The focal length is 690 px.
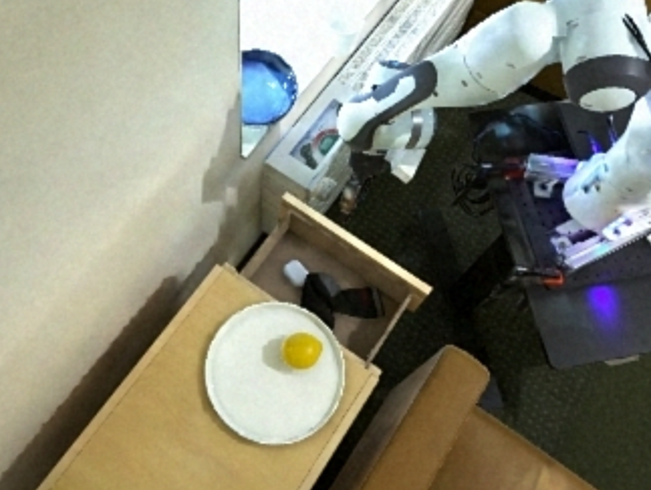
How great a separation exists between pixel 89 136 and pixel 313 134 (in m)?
0.868

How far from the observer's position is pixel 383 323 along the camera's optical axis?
157.7 centimetres

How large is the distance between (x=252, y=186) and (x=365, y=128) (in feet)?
1.927

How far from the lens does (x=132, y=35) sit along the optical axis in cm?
80.5

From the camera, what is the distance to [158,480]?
1.238 metres

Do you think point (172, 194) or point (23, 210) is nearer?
point (23, 210)

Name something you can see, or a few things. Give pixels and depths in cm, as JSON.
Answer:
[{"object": "white plate", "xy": [279, 410], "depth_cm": 130.1}]

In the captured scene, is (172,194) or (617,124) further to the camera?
(617,124)

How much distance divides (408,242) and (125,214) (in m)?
1.288

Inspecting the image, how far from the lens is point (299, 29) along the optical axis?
158.1cm

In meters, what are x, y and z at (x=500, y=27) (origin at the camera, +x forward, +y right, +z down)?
(0.933, 0.238, -0.301)

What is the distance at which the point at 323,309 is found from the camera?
5.050 ft

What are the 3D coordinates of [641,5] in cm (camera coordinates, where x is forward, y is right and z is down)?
(90.3, 41.3, -31.8)

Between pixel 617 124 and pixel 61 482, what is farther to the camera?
pixel 617 124

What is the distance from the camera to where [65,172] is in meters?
0.859

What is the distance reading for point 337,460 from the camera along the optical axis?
1.985 metres

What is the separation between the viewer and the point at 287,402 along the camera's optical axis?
1.308 metres

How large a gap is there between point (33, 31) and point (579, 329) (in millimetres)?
1179
